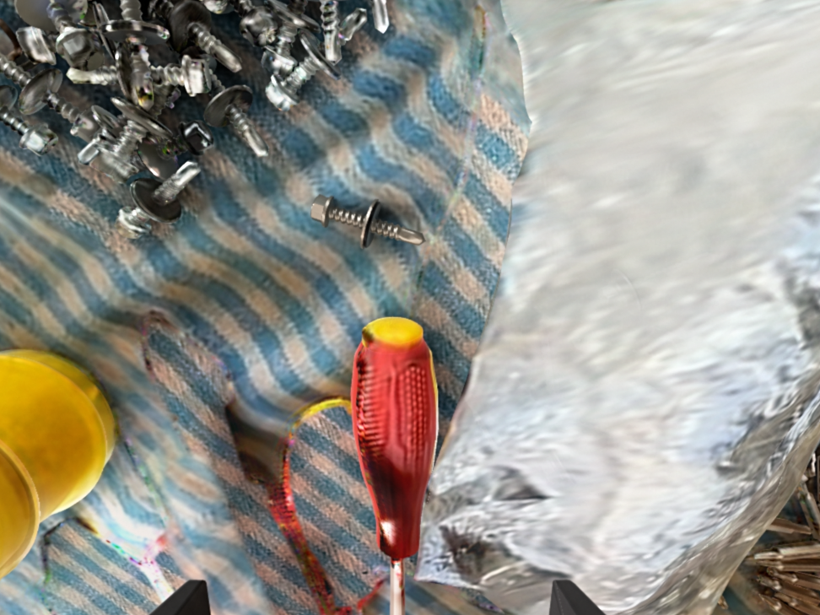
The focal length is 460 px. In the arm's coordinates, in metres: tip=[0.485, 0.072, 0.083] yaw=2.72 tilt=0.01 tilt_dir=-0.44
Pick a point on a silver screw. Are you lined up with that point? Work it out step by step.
Silver screw: pixel (318, 212)
Where the gripper would land: (386, 455)
Offset right in the image ~ -0.018 m
Offset up in the image ~ 0.063 m
Image right, in the arm's axes = (cos(yaw), sin(yaw)) = (cos(2.72), sin(2.72)) = (-0.912, 0.409)
Image up, in the arm's axes = (-sin(yaw), cos(yaw)) = (-0.409, -0.912)
Move = offset right * image right + offset up * image up = -0.018 * (-0.912, 0.409) + 0.063 * (-0.409, -0.912) = (-0.009, -0.065) m
Target = tip + move = (0.485, 0.072) + (-0.009, -0.065) = (0.476, 0.007) m
Length of the move = sqrt((-0.009)**2 + (-0.065)**2) = 0.066 m
Lined up (within 0.02 m)? 0.066 >= 0.02, so no
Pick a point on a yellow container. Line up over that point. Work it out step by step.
Yellow container: pixel (80, 441)
Where the gripper would land: (386, 455)
Offset right in the image ~ -0.087 m
Offset up in the image ~ -0.001 m
Image right, in the arm's axes = (cos(yaw), sin(yaw)) = (cos(2.72), sin(2.72)) = (-0.912, 0.409)
Image up, in the arm's axes = (-sin(yaw), cos(yaw)) = (-0.409, -0.912)
Move = offset right * image right + offset up * image up = -0.087 * (-0.912, 0.409) + (-0.001) * (-0.409, -0.912) = (0.080, -0.035) m
Target = tip + move = (0.485, 0.072) + (0.080, -0.035) = (0.565, 0.037) m
Length of the move = sqrt(0.080**2 + (-0.035)**2) = 0.087 m
Lined up already (within 0.02 m)? 0.087 >= 0.02, so no
